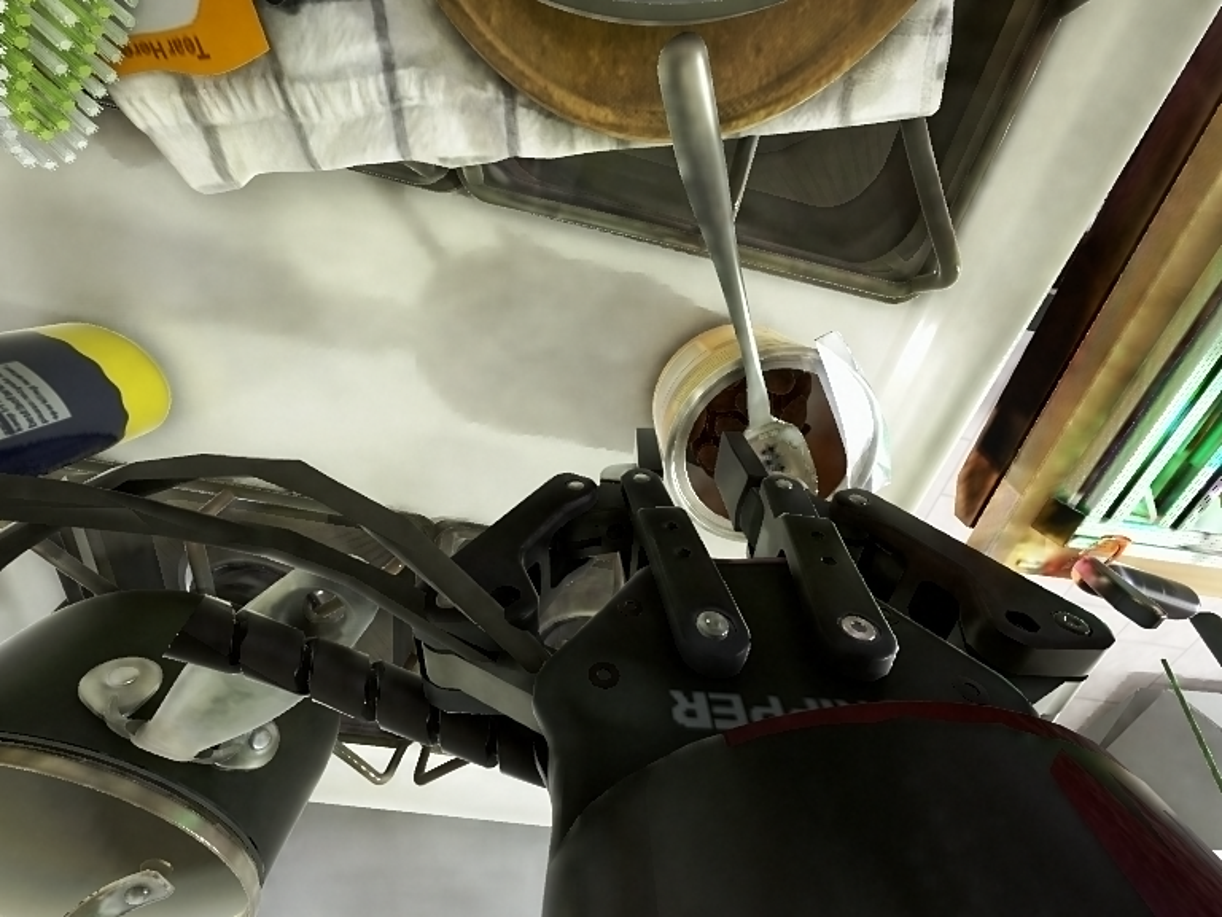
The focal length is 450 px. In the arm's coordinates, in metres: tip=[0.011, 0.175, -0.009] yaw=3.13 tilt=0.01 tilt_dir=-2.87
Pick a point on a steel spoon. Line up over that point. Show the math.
Steel spoon: at (782, 446)
Going straight down, the gripper lands at: (680, 449)
Offset right in the picture ≈ 0.045 m
Offset up in the picture ≈ 0.000 m
Picture right, in the arm's axes = (cos(yaw), sin(yaw)) = (cos(3.13), sin(3.13)) = (-1.000, 0.012)
Picture up, in the arm's axes = (-sin(yaw), cos(yaw)) = (-0.012, -1.000)
Move = offset right * picture right + offset up * picture up = 0.045 * (-1.000, 0.012) + 0.000 * (-0.012, -1.000) = (-0.045, 0.001) m
Goal = tip + move = (0.011, 0.175) + (-0.045, 0.001) = (-0.034, 0.176) m
Distance to move = sqrt((-0.045)^2 + 0.001^2) = 0.045 m
Lined up already (within 0.02 m)? 0.045 >= 0.02, so no
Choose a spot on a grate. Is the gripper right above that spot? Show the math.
Grate: at (936, 204)
Going straight down, the gripper lands at: (680, 449)
Offset right in the picture ≈ 0.087 m
Offset up in the picture ≈ 0.093 m
Picture right, in the arm's axes = (cos(yaw), sin(yaw)) = (cos(3.13), sin(3.13)) = (-1.000, 0.012)
Picture up, in the arm's axes = (-sin(yaw), cos(yaw)) = (-0.012, -1.000)
Move = offset right * picture right + offset up * picture up = 0.087 * (-1.000, 0.012) + 0.093 * (-0.012, -1.000) = (-0.088, -0.092) m
Goal = tip + move = (0.011, 0.175) + (-0.088, -0.092) = (-0.077, 0.083) m
Distance to move = sqrt((-0.088)^2 + (-0.092)^2) = 0.127 m
Lined up (within 0.02 m)? 0.127 >= 0.02, so no
